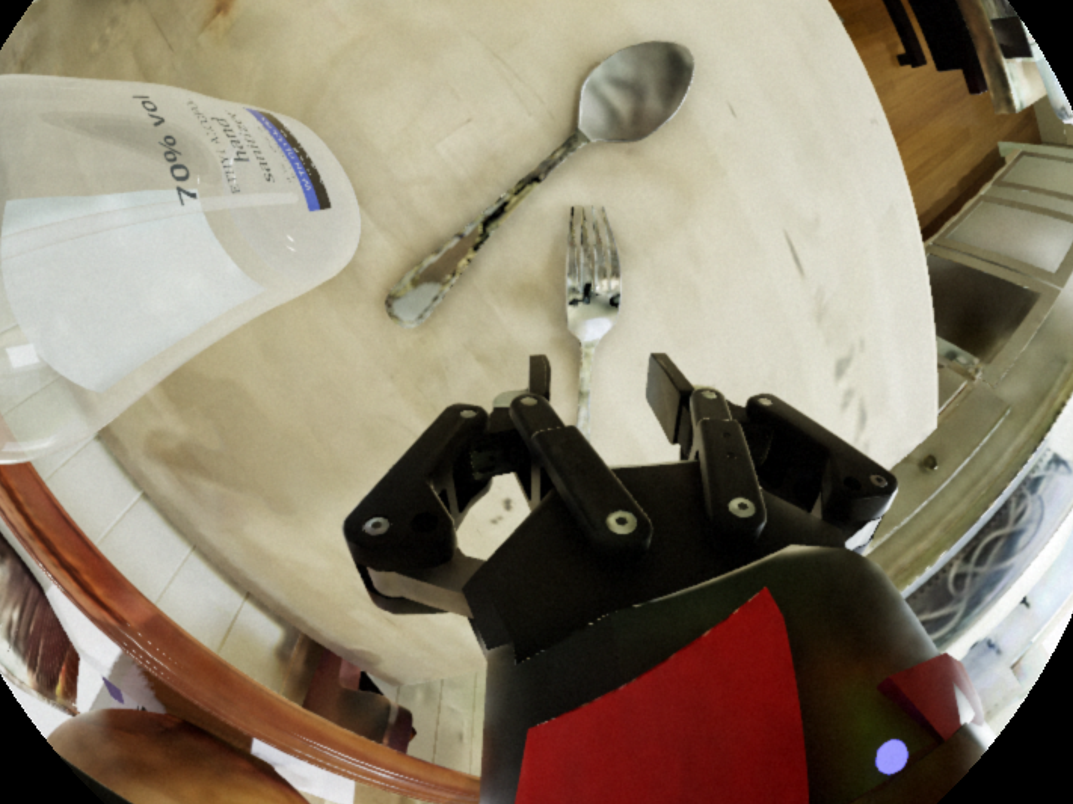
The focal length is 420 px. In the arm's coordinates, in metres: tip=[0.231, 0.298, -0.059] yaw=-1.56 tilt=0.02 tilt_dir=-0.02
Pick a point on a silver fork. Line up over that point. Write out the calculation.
Silver fork: pixel (587, 306)
Spot straight below the gripper: (584, 341)
Offset right in the picture ≈ 0.000 m
Offset up in the picture ≈ 0.019 m
Picture right, in the arm's axes = (cos(yaw), sin(yaw)) = (cos(-1.56), sin(-1.56)) = (0.011, -1.000)
Picture up, in the arm's axes = (-sin(yaw), cos(yaw)) = (1.000, 0.011)
Move = offset right * picture right + offset up * picture up = 0.000 * (0.011, -1.000) + 0.019 * (1.000, 0.011) = (0.019, 0.000) m
Goal = tip + move = (0.231, 0.298) + (0.019, 0.000) = (0.250, 0.298) m
Length of the move = sqrt(0.019^2 + 0.000^2) = 0.019 m
Already lined up (within 0.02 m)? 0.019 < 0.02, so yes
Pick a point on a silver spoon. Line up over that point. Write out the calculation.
Silver spoon: pixel (634, 86)
Spot straight below the gripper: (584, 341)
Offset right in the picture ≈ 0.024 m
Offset up in the picture ≈ 0.126 m
Picture right, in the arm's axes = (cos(yaw), sin(yaw)) = (cos(-1.56), sin(-1.56)) = (0.011, -1.000)
Picture up, in the arm's axes = (-sin(yaw), cos(yaw)) = (1.000, 0.011)
Move = offset right * picture right + offset up * picture up = 0.024 * (0.011, -1.000) + 0.126 * (1.000, 0.011) = (0.126, -0.023) m
Goal = tip + move = (0.231, 0.298) + (0.126, -0.023) = (0.357, 0.275) m
Length of the move = sqrt(0.126^2 + (-0.023)^2) = 0.128 m
Already lined up (within 0.02 m)? 0.128 >= 0.02, so no
